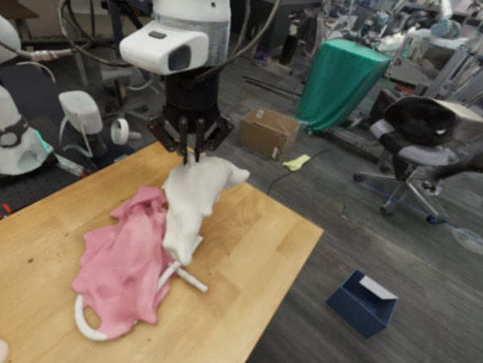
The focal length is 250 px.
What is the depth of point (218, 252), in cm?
57.2
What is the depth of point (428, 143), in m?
1.414
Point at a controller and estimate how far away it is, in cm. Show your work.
Location: (119, 139)
Endpoints: (126, 121), (126, 142)
Apparent size = 142 - 121 = 21 px
Physical size: about 7.0 cm
Depth = focal length * physical size / apparent size = 250 * 7.0 / 21 = 83.3 cm
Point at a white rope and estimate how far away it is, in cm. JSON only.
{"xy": [80, 317], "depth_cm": 43.5}
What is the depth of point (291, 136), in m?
2.238
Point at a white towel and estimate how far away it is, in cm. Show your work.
Location: (201, 181)
Endpoints: (162, 243), (220, 158)
Apparent size = sqrt((220 - 162)^2 + (243 - 158)^2) = 103 px
Physical size: about 17.4 cm
Depth = focal length * physical size / apparent size = 250 * 17.4 / 103 = 42.2 cm
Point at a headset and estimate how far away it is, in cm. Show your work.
Location: (75, 103)
Endpoints: (80, 90), (81, 151)
Apparent size = sqrt((81 - 80)^2 + (151 - 90)^2) = 61 px
Physical size: about 19.3 cm
Depth = focal length * physical size / apparent size = 250 * 19.3 / 61 = 79.1 cm
